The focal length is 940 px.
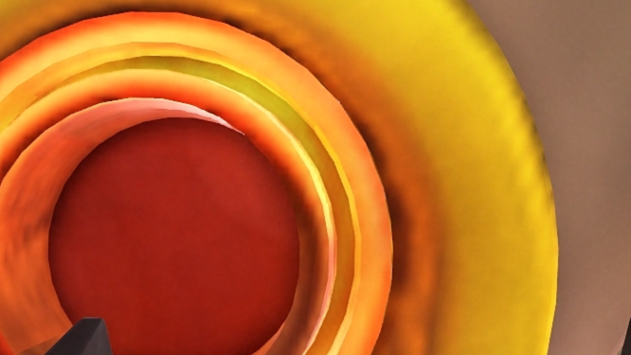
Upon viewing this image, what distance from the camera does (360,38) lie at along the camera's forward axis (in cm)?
15.2

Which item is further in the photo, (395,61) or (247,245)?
(247,245)

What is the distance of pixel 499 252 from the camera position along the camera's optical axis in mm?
150

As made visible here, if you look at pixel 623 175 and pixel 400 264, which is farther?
pixel 623 175

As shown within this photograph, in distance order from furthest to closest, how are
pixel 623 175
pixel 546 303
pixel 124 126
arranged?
pixel 623 175 → pixel 124 126 → pixel 546 303

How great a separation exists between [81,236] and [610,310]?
0.363 feet

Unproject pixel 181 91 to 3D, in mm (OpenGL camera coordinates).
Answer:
(-21, 13, -147)

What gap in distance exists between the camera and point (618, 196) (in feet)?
0.661

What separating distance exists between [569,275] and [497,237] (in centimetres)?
5.8

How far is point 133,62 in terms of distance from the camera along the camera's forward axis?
6.28 inches

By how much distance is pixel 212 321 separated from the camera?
0.176 m

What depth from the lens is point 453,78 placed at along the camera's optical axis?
15.1 cm

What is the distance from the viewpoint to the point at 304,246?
0.145 m

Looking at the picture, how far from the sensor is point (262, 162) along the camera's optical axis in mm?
176

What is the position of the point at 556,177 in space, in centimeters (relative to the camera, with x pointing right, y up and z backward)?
(5.2, 0.0, -20.2)

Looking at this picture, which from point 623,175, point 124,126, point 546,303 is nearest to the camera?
point 546,303

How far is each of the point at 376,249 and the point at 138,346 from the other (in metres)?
0.054

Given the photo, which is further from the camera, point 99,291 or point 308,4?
point 99,291

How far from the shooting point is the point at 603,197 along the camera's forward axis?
20.2 cm

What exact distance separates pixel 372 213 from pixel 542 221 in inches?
1.07

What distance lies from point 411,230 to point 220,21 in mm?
46

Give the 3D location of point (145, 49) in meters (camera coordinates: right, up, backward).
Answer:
(-0.028, 0.021, -0.156)

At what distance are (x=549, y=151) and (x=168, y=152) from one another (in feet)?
0.269
